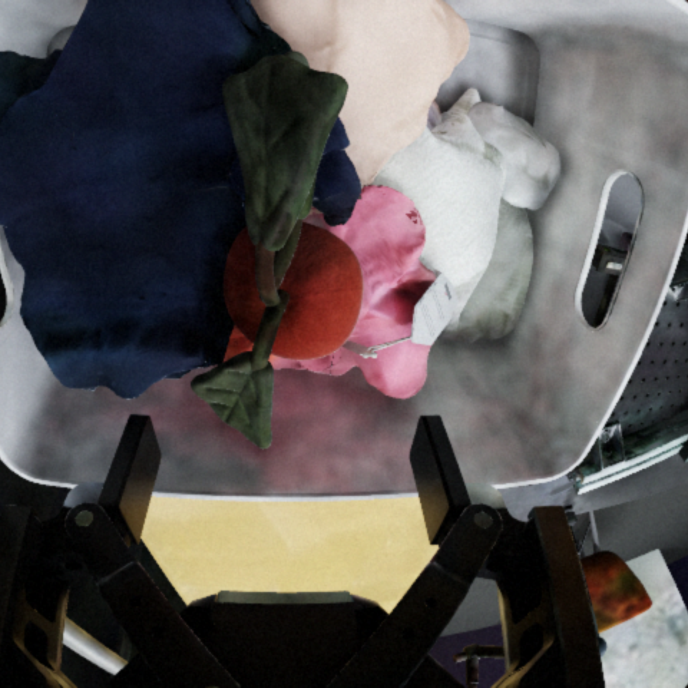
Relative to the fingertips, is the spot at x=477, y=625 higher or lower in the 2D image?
The spot at x=477, y=625 is lower in the 2D image.
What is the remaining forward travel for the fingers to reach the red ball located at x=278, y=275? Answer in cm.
Still 7.0 cm.
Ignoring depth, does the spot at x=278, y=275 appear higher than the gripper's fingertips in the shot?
Yes.
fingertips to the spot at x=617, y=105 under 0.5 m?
yes
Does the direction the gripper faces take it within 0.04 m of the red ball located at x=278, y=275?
yes
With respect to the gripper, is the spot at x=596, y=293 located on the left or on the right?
I'm going with right.
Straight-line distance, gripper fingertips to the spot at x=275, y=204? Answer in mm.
About 80 mm from the spot at x=275, y=204.
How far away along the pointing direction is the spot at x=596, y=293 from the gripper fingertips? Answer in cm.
18.1 cm in the pointing direction.
